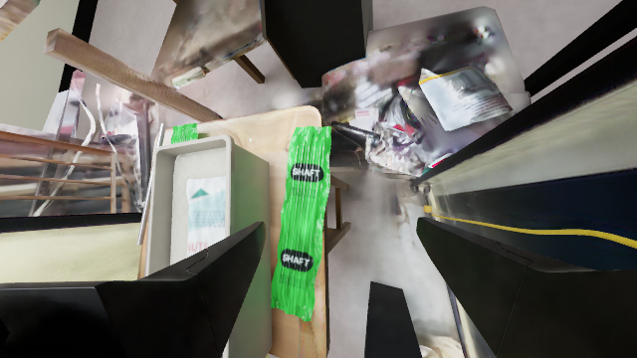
Prompt: What distance is there between the grey printed plastic bag near (472, 104) and the crumpled silvery plastic bag near (399, 145) (mm)?
Response: 250 mm

Prompt: Tell me the depth offset from the grey printed plastic bag near (472, 104) to the crumpled silvery plastic bag near (399, 145). Give it in mm.
Response: 156 mm

Prompt: Could you estimate how far point (231, 343) is from the camera (mm)?
Response: 169 mm

Prompt: What's the z-distance of point (627, 1) from the camera (mm)?
Response: 344 mm

Prompt: In this picture, how far from the camera is point (377, 136) (mm)?
Response: 805 mm

Prompt: Say whether point (217, 277) is located less than 200 mm from the camera that shot this.
Response: Yes

Prompt: how far is it point (611, 278) to point (596, 323)
Give it in mm.
Response: 12 mm

Prompt: Measure point (377, 136) to point (627, 1), straight line. Give it in mm.
Response: 578 mm

